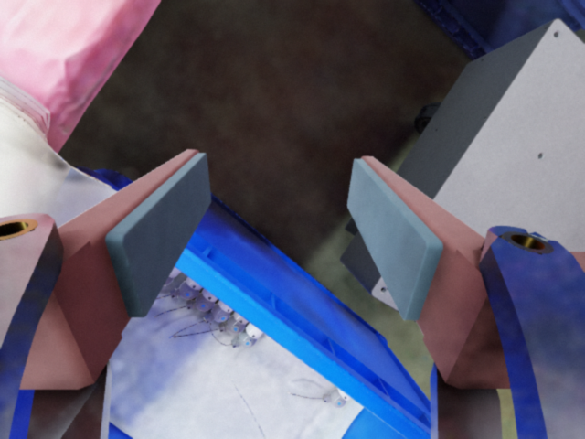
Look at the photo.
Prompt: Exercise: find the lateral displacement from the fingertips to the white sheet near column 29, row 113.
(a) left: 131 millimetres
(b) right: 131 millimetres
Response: a

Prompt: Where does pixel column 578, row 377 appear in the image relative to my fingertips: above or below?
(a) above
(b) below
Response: b

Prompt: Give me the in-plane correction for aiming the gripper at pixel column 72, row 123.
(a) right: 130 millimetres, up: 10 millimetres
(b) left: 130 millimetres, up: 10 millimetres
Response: b

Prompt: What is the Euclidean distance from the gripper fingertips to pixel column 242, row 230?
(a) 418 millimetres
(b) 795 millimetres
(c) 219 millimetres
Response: a

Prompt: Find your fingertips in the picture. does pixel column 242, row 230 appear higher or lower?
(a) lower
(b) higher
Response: a

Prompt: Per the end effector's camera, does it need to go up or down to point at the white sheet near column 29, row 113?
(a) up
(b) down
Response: a

